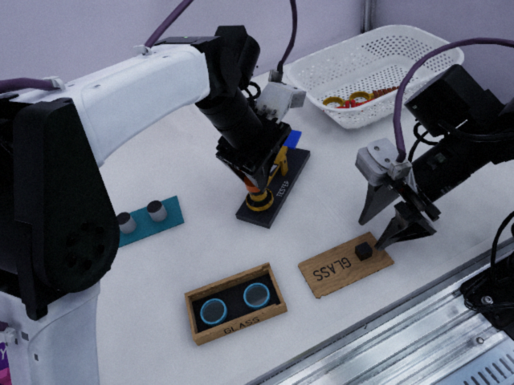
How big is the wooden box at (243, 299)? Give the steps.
True span ≈ 14.0 cm
Edge pixels: (189, 320), (278, 286)
Span in the image = √((278 - 189)² + (320 - 286)²) = 95 px
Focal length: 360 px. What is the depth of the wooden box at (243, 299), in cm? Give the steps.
Depth = focal length · true span / span in the image = 360 · 14.0 / 95 = 53.1 cm
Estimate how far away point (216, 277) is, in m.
0.594
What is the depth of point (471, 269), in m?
0.551
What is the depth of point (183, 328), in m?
0.545
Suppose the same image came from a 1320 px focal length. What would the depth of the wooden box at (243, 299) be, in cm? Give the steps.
Depth = focal length · true span / span in the image = 1320 · 14.0 / 95 = 194.5 cm
